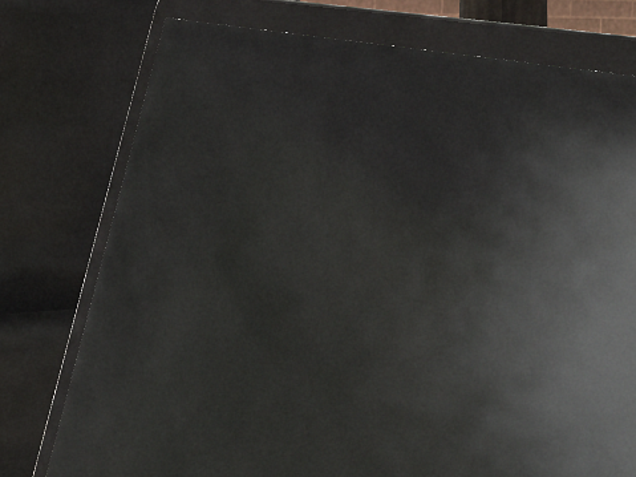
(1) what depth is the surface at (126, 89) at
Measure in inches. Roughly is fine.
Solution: ~29 inches
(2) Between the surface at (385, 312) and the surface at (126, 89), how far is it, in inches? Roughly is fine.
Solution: ~15 inches
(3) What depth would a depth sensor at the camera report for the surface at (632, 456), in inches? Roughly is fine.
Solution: ~13 inches
